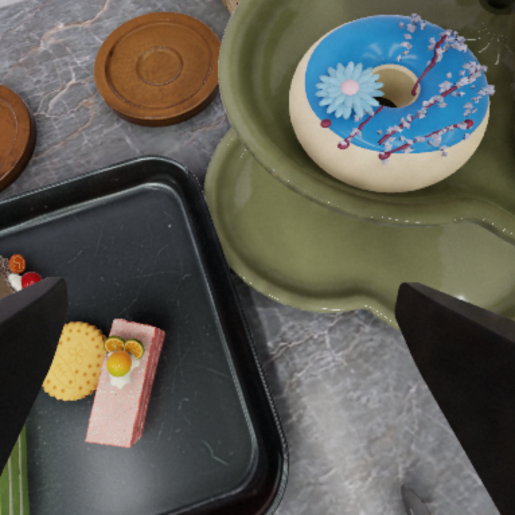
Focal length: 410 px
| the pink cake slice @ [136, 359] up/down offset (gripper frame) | down 0.102 m |
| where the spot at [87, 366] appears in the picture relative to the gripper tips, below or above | below |
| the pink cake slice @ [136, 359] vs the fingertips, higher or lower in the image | lower |
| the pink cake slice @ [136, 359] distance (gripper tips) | 0.154 m |
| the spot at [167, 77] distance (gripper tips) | 0.275 m |
